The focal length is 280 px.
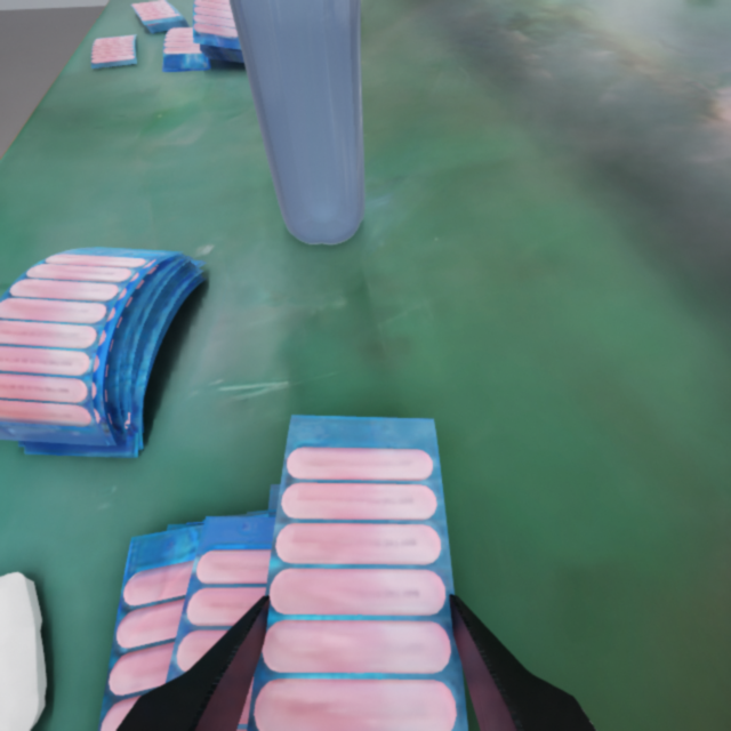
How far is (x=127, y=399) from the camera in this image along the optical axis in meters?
0.136

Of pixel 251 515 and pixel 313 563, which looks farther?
pixel 251 515

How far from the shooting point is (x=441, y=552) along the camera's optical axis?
0.087 m

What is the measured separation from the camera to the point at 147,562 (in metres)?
0.111

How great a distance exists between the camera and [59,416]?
0.124m

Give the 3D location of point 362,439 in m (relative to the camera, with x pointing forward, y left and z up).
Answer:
(0.103, 0.001, -0.027)

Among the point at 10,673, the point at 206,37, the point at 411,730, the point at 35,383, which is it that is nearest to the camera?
the point at 411,730

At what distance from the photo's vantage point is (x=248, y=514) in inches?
4.89

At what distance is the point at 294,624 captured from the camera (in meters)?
0.078

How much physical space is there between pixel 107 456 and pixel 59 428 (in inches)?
0.89

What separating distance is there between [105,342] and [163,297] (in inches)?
1.62

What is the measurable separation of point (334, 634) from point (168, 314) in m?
0.166

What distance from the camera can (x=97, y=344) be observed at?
123mm

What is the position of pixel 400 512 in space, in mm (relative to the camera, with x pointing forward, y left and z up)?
(91, -11, -48)

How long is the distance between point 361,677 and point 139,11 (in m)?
0.795

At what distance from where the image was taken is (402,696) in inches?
2.84

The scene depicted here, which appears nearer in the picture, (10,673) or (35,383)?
(10,673)

